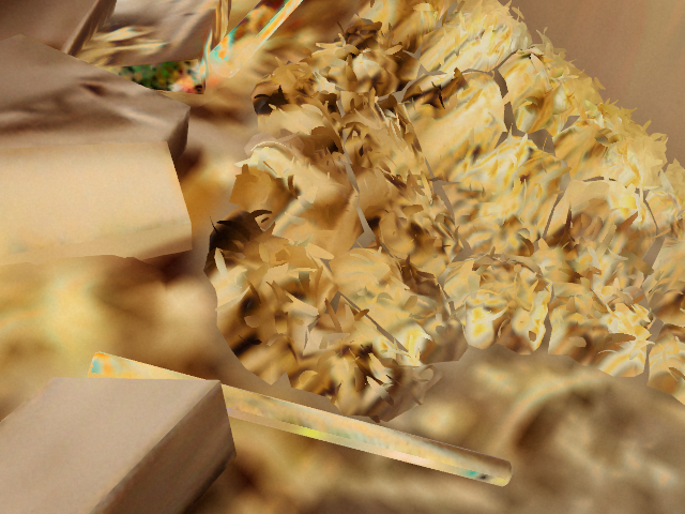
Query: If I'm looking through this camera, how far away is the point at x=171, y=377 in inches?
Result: 10.0 inches
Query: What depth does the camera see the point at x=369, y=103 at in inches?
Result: 15.2 inches
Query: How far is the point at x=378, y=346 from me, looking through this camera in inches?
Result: 12.2 inches
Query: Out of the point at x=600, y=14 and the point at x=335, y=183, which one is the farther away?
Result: the point at x=600, y=14
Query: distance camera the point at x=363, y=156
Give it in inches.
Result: 14.5 inches
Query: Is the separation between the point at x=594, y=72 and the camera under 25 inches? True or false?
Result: true
